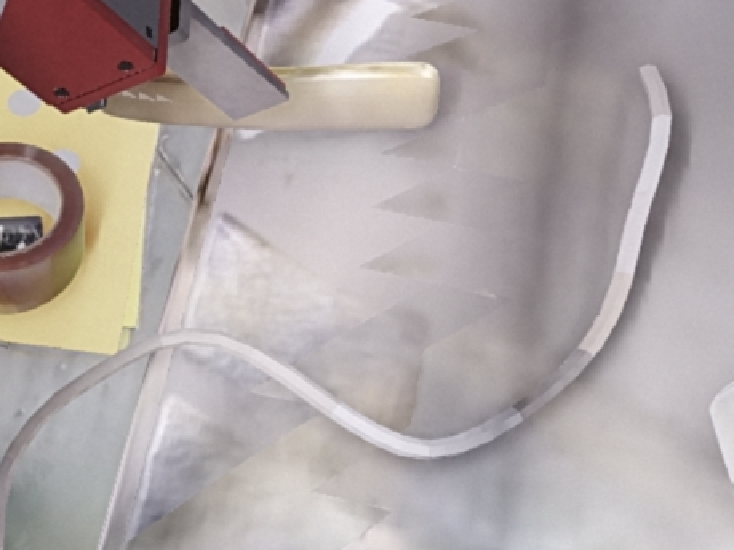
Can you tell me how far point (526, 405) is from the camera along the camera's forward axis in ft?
1.988

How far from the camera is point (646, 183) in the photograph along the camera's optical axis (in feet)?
2.119

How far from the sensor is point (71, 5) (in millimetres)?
488

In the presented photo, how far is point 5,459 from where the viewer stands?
60.0 centimetres

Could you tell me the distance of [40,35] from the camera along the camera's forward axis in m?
0.500

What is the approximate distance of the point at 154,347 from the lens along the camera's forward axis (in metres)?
0.605

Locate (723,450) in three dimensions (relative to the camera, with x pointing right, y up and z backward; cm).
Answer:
(12.3, -6.0, -59.6)

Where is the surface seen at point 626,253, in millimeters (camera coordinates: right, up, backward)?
(96, 8, -635)

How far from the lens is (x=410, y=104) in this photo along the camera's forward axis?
655 mm

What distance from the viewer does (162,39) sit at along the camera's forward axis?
1.712ft

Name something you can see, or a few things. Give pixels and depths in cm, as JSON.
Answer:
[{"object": "white cord", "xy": [397, 445], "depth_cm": 59.3}]
